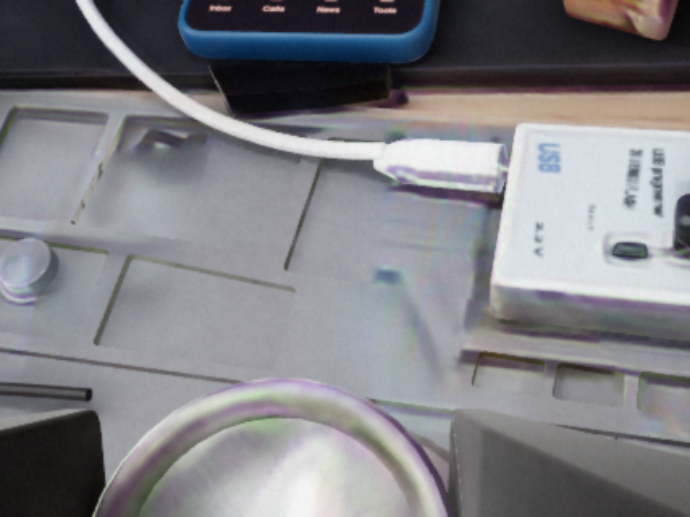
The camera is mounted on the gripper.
Tell which is farther away: the small round cap located at [26, 278] or the white chip programmer located at [600, 223].
Answer:
Between the white chip programmer located at [600, 223] and the small round cap located at [26, 278], the one that lies farther from the camera is the small round cap.
Tell which is farther away: point [466, 401] or point [180, 188].
Answer:
Between point [180, 188] and point [466, 401], the one that lies farther from the camera is point [180, 188].
Tell which is farther away: point [269, 427] or the white usb cable located at [353, 151].
Answer:
Between the white usb cable located at [353, 151] and point [269, 427], the one that lies farther from the camera is the white usb cable located at [353, 151].
Does point [31, 351] sit beyond the 10 cm mark from the camera? Reply YES or NO.
Answer:
YES
How far is it from the small round cap located at [26, 278] over to the white usb cable located at [353, 151]? No need to be exact.
Answer:
The small round cap located at [26, 278] and the white usb cable located at [353, 151] sit about 10 cm from each other.
How far into the scene is point [199, 231], counting from the camera? No need to be exact.
Answer:
Point [199, 231] lies at roughly 25 cm from the camera.
What's the z-distance of point [474, 323] from the camera? No need to be exact.
Answer:
Point [474, 323] has a depth from the camera of 22 cm.
